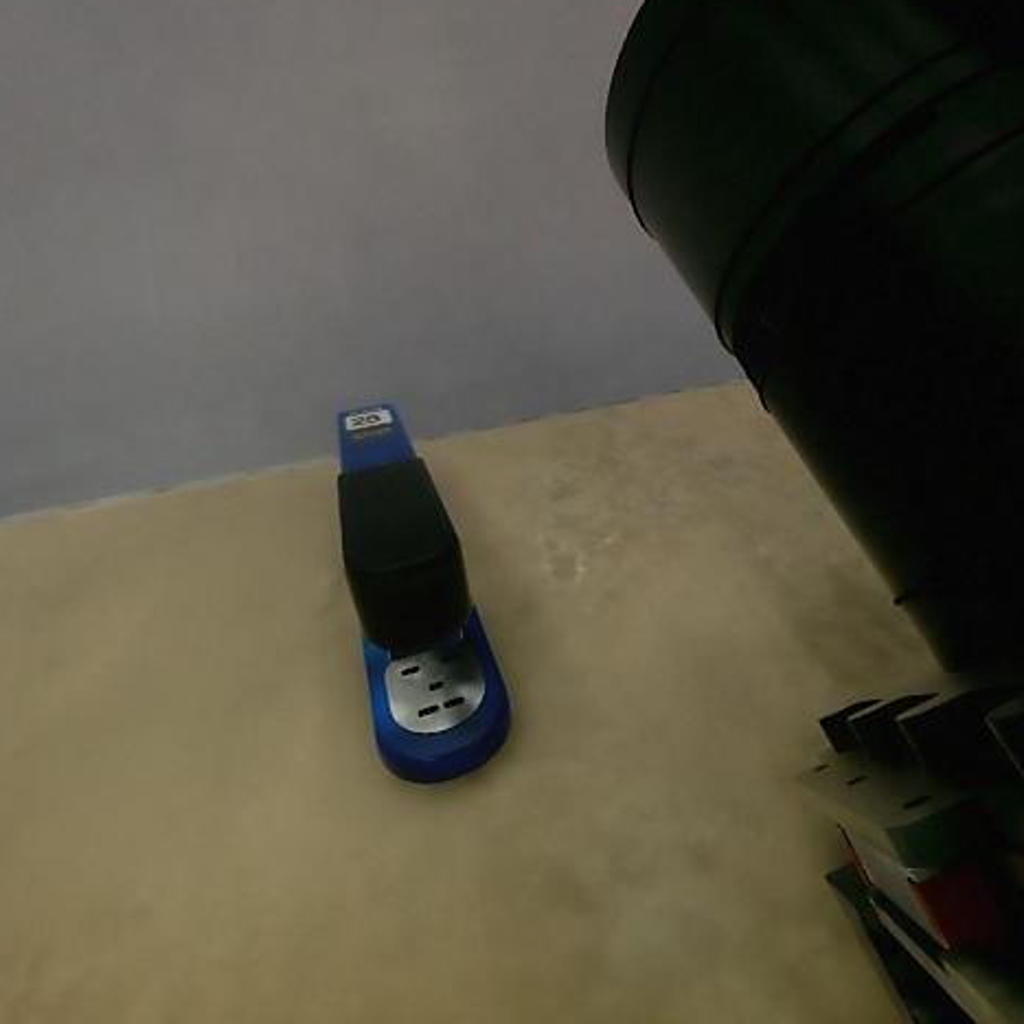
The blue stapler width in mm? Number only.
24
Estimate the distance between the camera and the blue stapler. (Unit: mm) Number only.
149
